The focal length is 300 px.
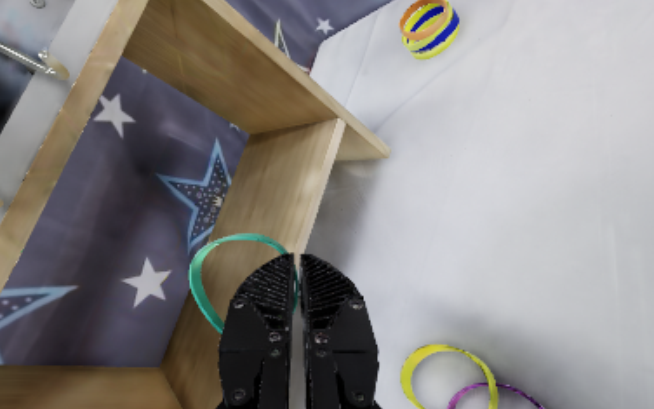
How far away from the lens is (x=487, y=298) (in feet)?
0.94

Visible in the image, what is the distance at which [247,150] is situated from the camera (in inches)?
18.23

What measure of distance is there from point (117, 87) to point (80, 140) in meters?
0.08

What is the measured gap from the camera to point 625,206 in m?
0.25

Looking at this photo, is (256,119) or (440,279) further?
(256,119)

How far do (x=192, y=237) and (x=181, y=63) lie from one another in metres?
0.25

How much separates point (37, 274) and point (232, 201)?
24.3 cm

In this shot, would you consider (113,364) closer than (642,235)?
No

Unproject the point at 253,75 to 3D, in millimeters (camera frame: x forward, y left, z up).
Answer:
(306, 82, 135)

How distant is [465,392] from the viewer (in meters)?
0.27

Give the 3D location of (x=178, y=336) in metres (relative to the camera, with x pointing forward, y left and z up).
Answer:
(0.402, 0.215, -0.185)

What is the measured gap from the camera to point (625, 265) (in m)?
0.24

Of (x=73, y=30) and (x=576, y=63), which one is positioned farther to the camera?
(x=576, y=63)

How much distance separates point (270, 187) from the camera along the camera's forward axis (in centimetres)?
38.2

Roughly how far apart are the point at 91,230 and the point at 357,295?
37.2cm

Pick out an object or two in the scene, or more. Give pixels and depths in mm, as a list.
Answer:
- yellow wristband (413, 399): 273 mm
- green wristband (193, 274): 179 mm
- orange wristband (418, 35): 399 mm

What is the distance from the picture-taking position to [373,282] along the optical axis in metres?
0.36

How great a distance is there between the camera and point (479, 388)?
0.871ft
